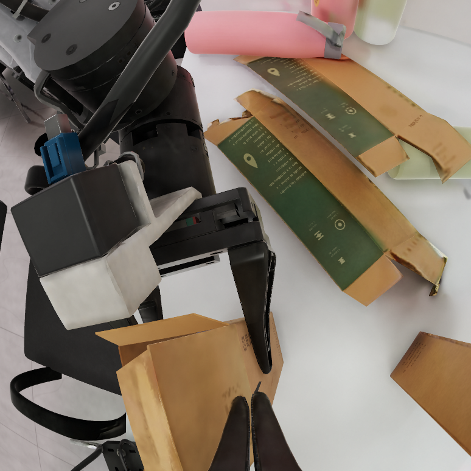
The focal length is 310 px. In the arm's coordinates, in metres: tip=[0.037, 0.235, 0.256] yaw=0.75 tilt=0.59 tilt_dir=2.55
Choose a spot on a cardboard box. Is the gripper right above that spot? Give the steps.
Cardboard box: pixel (269, 154)
Where the gripper would land: (282, 320)
Offset right in the image ≈ -0.006 m
Offset up in the image ≈ 0.172 m
Image right, in the arm's axes = (cos(yaw), sin(yaw)) = (cos(0.75), sin(0.75)) = (0.732, 0.682)
Image up, in the arm's axes = (-sin(yaw), cos(yaw)) = (-0.682, 0.732)
Move = offset right × image right + offset up × image up = -0.006 × (0.732, 0.682) + 0.172 × (-0.682, 0.732) = (-0.122, 0.122) m
Target = tip + move = (0.037, 0.235) + (-0.122, 0.122) = (-0.085, 0.357) m
Length of the move = √((-0.122)² + 0.122²) = 0.173 m
Lined up (within 0.02 m)? 0.173 ≥ 0.02, so no
